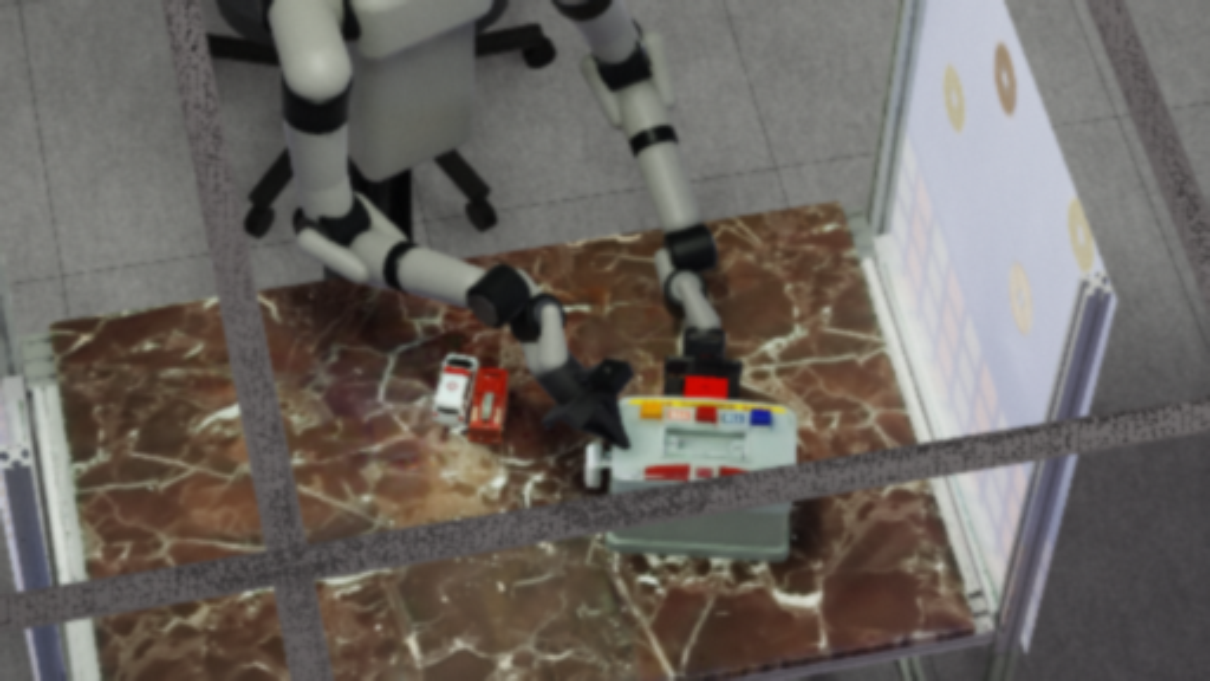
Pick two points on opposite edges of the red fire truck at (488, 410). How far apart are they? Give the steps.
Physical size ≈ 10.2 cm
Edges: (484, 444), (493, 369)
Size in the image = √((493 − 484)² + (444 − 369)²) = 76 px
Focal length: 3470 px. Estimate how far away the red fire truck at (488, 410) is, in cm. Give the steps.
Depth = focal length × physical size / size in the image = 3470 × 10.2 / 76 = 465.7 cm
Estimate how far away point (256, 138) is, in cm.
583.1
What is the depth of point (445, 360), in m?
4.621
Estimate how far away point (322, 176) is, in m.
4.387
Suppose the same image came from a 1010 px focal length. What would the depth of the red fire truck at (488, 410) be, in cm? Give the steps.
Depth = focal length × physical size / size in the image = 1010 × 10.2 / 76 = 135.6 cm
